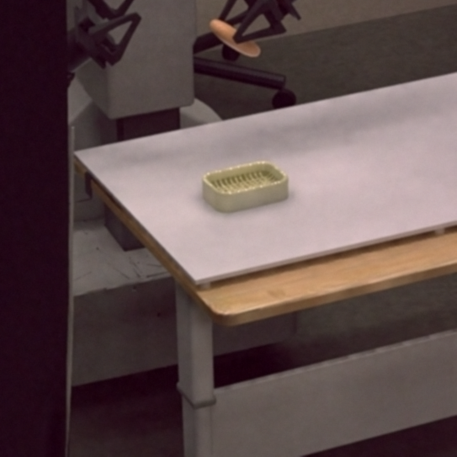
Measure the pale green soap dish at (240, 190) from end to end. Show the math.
Actual size ≈ 13.6 cm
Edges: (202, 196), (288, 177)
Apparent size = √((288 − 202)² + (196 − 177)²) = 88 px
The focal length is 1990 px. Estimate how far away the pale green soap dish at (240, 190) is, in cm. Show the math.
Depth = focal length × actual size ÷ apparent size = 1990 × 13.6 ÷ 88 = 307.5 cm
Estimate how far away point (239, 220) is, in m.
3.012
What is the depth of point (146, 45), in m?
3.519
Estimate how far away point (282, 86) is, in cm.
481.7
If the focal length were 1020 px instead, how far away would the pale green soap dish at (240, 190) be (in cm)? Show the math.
Depth = focal length × actual size ÷ apparent size = 1020 × 13.6 ÷ 88 = 157.6 cm
